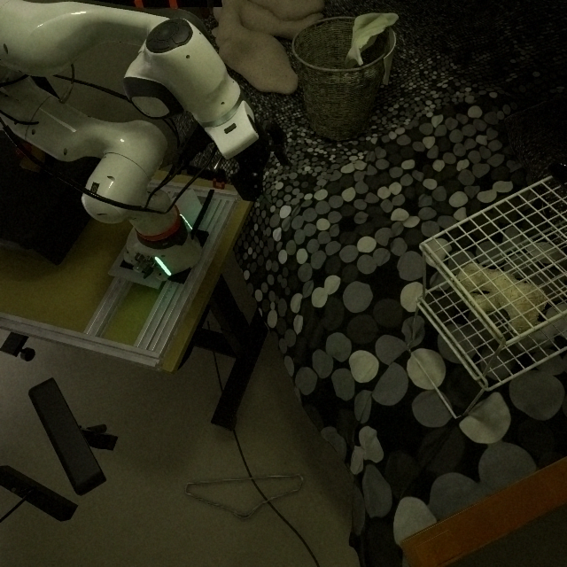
Tell me by how much the hanger @ column 223, row 480 is farther from the camera than the cloth @ column 368, row 24. Answer in feet. -> 1.6
Give the range difference of the wicker basket @ column 349, row 112 relative to the white wire shelf rack @ column 485, row 386. Answer in feet. -> 1.6
Tell me which of the spot at pixel column 196, row 483 and the spot at pixel column 339, row 273 sits nearer to the lens. -> spot at pixel column 339, row 273
Is the spot at pixel column 462, row 547 more distant from the camera than 1.7 feet? -> Yes.
Between the spot at pixel column 130, row 253 and the spot at pixel column 350, row 503, which is nearer the lens? -> spot at pixel column 130, row 253
What's nearer the camera in this picture, the spot at pixel column 252, row 189 or the spot at pixel column 376, row 407? -> spot at pixel column 252, row 189
